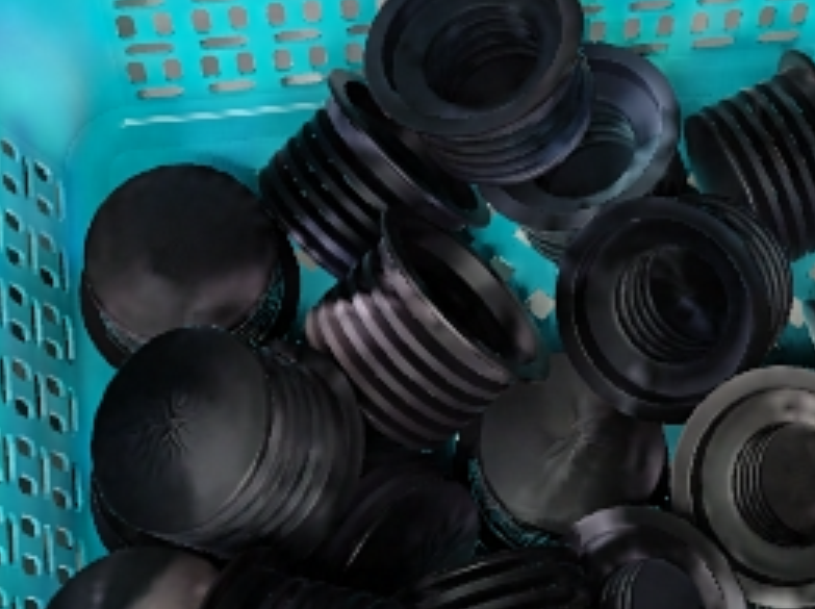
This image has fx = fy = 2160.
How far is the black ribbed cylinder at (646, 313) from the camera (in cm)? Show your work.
Actual size ≈ 4.1 cm
Edge pixels: (574, 368), (767, 223)
Size in pixels = √((767 − 574)² + (368 − 223)²) = 241 px
Depth = focal length × actual size ÷ size in pixels = 2160 × 4.1 ÷ 241 = 36.7 cm
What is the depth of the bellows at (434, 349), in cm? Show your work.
Actual size ≈ 3.2 cm
Edge pixels: (365, 255), (481, 412)
Size in pixels = √((481 − 365)² + (412 − 255)²) = 195 px
Depth = focal length × actual size ÷ size in pixels = 2160 × 3.2 ÷ 195 = 35.4 cm
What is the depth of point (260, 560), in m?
0.32
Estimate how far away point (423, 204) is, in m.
0.36
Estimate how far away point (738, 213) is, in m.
0.37
